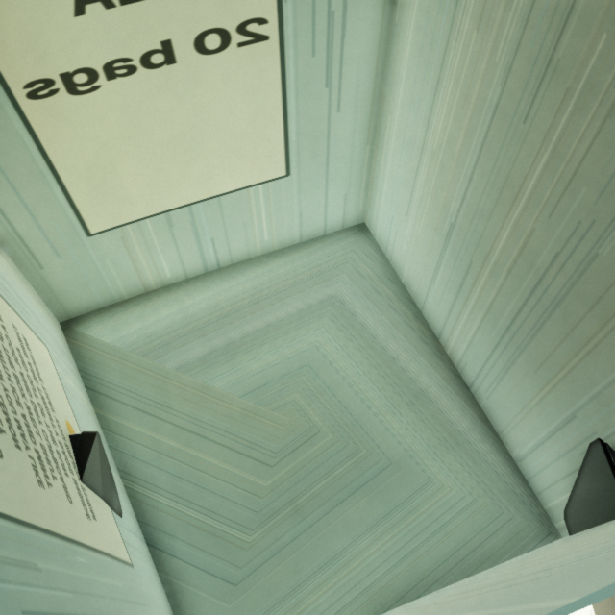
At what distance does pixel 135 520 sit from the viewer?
5.12 inches

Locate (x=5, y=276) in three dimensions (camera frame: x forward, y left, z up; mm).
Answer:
(112, 47, 5)

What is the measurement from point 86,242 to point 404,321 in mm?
64

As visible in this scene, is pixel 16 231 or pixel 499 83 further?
pixel 16 231

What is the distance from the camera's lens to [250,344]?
0.148m

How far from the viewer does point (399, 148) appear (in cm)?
12.5

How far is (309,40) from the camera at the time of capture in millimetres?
105

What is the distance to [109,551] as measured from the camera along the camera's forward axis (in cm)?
9.4

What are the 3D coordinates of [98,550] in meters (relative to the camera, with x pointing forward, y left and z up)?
(0.088, 0.025, -0.030)

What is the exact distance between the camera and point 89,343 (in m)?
0.148

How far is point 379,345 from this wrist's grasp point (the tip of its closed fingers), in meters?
0.033

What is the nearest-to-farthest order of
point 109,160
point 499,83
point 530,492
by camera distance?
point 499,83, point 109,160, point 530,492

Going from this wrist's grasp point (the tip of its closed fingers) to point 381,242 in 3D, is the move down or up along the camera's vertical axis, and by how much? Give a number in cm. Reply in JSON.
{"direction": "up", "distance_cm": 3.4}

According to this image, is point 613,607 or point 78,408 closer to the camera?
point 613,607

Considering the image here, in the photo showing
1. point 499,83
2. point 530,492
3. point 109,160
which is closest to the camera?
point 499,83

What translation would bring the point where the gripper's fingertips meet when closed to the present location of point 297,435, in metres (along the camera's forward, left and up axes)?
(0.021, 0.008, -0.005)

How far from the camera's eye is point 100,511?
10.1cm

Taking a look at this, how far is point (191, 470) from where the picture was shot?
13.7 centimetres

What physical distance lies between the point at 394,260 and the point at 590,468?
0.203ft

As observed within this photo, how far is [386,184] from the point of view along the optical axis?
0.138 metres

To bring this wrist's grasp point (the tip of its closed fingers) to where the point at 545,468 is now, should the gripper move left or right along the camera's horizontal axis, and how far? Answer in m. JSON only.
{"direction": "right", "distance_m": 0.035}

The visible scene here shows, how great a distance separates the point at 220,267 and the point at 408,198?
4.6 cm

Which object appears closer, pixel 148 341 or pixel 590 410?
pixel 590 410

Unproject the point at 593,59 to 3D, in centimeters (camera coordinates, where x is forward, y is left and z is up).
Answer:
(7.1, -2.8, 2.4)

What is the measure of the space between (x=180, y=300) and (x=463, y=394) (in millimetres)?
61

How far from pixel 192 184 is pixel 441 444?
67mm

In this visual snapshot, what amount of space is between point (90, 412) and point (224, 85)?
66mm
